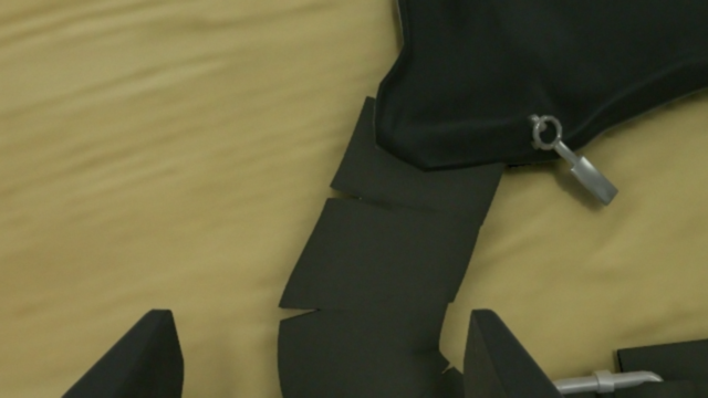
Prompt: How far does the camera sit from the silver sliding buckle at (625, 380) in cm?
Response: 15.1

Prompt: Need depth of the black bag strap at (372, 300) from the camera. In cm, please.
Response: 15.9

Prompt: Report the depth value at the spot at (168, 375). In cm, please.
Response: 9.8

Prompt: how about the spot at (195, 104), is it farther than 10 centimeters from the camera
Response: yep

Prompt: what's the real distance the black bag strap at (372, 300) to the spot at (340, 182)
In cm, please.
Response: 3.0

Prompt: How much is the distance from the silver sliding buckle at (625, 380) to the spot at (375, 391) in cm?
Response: 5.5

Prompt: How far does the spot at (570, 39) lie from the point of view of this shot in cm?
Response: 17.1

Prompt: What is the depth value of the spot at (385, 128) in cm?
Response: 16.2

